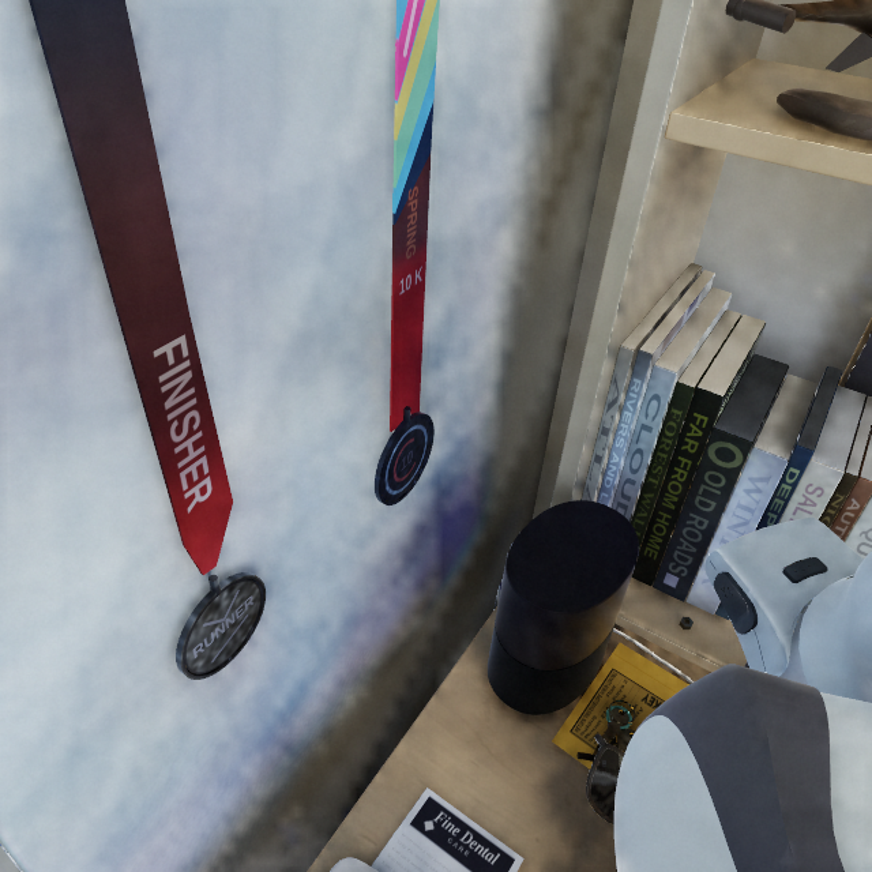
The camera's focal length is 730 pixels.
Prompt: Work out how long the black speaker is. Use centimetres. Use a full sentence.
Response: The actual length of the black speaker is close to 20.0 centimetres.

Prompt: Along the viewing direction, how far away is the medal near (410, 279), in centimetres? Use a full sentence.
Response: Relative to the camera, the medal near (410, 279) sits at a depth of 52.0 centimetres.

